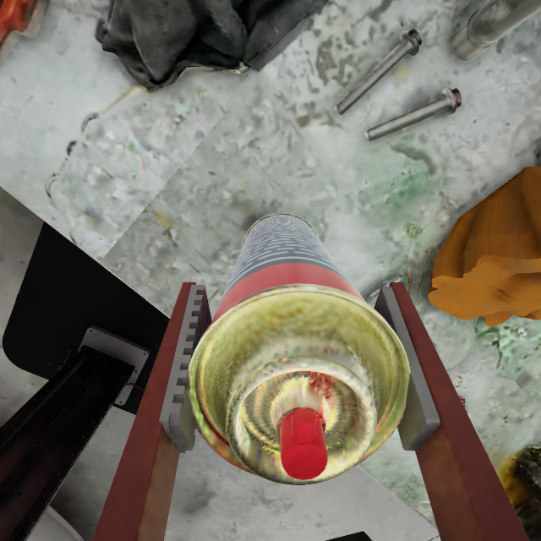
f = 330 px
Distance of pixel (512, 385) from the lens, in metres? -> 0.302 metres
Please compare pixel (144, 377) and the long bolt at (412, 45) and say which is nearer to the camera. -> the long bolt at (412, 45)
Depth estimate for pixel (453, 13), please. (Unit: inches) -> 8.6 inches
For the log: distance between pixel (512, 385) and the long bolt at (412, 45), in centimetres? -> 29.6 centimetres
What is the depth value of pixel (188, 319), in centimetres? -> 8.9 centimetres
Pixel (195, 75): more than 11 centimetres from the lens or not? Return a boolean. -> true
